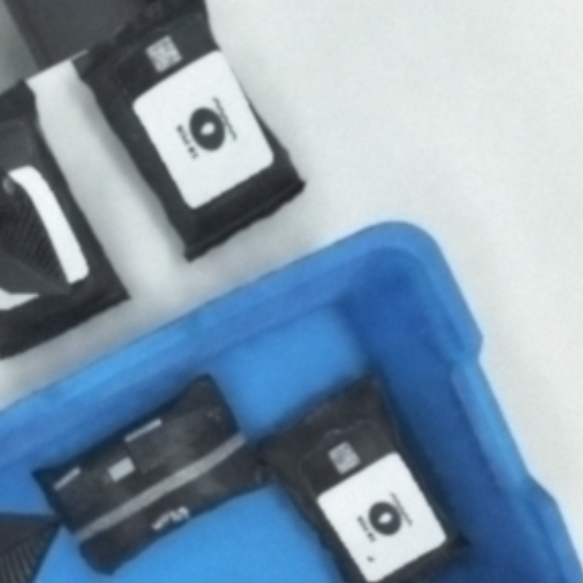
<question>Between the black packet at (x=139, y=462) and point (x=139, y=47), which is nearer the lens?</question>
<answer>Pretty sure it's the black packet at (x=139, y=462).</answer>
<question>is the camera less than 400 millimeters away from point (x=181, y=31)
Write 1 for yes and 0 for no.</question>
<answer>1</answer>
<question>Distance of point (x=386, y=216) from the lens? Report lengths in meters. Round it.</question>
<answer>Maybe 0.32 meters.</answer>
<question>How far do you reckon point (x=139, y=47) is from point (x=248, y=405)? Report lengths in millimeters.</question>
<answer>They're about 209 millimeters apart.</answer>
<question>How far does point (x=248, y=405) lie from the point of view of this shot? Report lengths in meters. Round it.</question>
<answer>About 0.28 meters.</answer>
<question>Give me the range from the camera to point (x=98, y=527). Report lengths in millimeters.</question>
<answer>221 millimeters or so.</answer>
